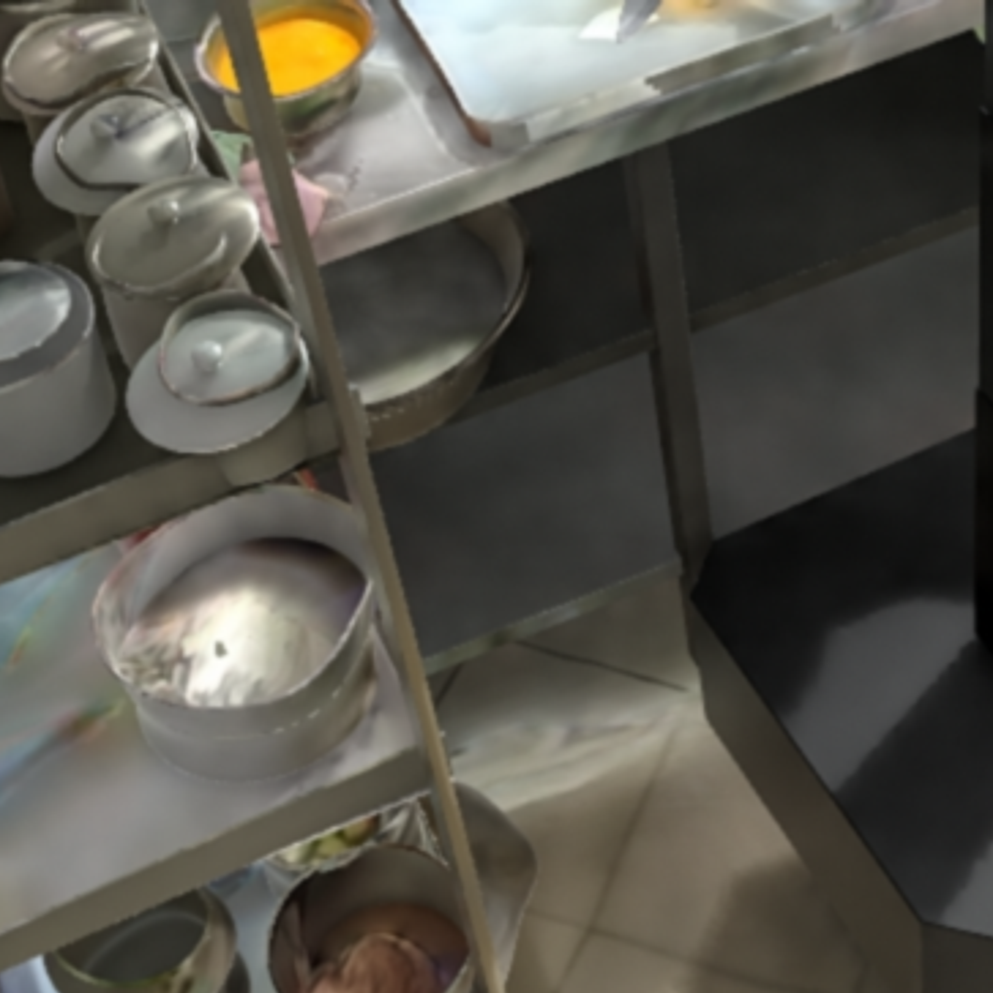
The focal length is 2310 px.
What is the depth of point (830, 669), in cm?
239.9
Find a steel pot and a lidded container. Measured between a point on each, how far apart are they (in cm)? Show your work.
Steel pot: pixel (113, 628), depth ≈ 170.0 cm
Lidded container: pixel (80, 148), depth ≈ 151.5 cm
Gap across the image ≈ 31.8 cm
Depth gap = 170.0 − 151.5 = 18.5 cm
Total distance = √(gap across the image² + depth gap²) = √(31.8² + 18.5²) = 36.8 cm
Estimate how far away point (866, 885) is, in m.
2.300
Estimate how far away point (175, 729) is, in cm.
165.1
